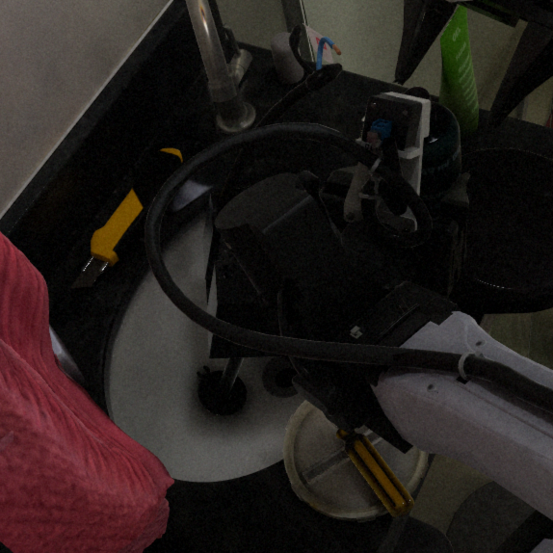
Please compare the gooseneck tap spout at (204,40) and point (92,25) and say which is nearer to the camera. -> The gooseneck tap spout at (204,40).
The yellow striped screwdriver at (394,500) and the green squeeze tube at (461,103): which one is nearer to the camera? -> The yellow striped screwdriver.
For this image, determine the depth of point (275,214). In centimeters, please. -> About 55.1 centimeters.
Which is more close to camera, point (425,240) or point (11,308)? -> Point (11,308).
For the log: distance between the gooseneck tap spout at (204,40) and the yellow striped screwdriver at (394,500), in centimeters? -> About 39.3 centimeters.
distance the green squeeze tube at (461,103) and point (11,308)
In centimeters, please. -> About 65.5 centimeters.
From this vantage point, how far off is point (84,288), in centimeters? -> About 95.6 centimeters.
Quick sanity check: point (164,114) more than 82 centimeters out from the camera? Reply YES or NO. -> YES.
